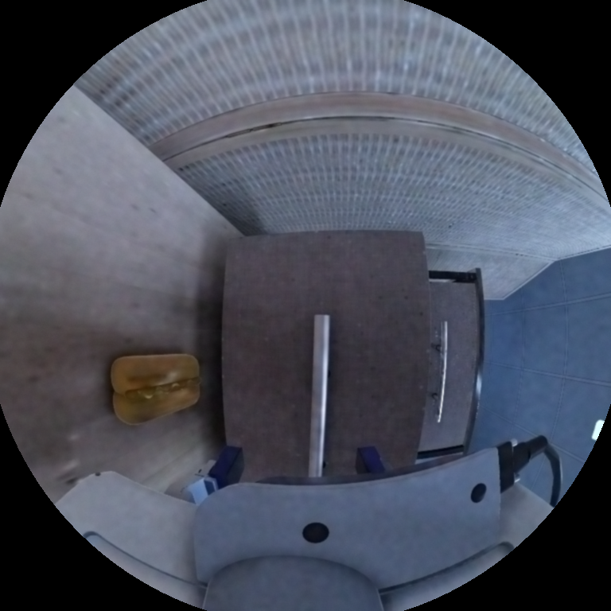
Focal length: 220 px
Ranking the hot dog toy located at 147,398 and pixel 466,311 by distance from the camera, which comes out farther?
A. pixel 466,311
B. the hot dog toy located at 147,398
A. pixel 466,311

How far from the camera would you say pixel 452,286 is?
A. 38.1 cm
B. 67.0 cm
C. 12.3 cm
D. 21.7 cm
A. 38.1 cm

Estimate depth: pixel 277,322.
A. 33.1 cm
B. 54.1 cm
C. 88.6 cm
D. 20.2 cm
D. 20.2 cm

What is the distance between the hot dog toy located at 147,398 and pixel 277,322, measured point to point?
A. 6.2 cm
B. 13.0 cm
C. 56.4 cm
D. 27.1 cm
B. 13.0 cm

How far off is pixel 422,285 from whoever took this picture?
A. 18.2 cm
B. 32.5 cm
A. 18.2 cm

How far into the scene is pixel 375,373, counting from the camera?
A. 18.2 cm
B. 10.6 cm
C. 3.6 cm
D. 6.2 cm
A. 18.2 cm

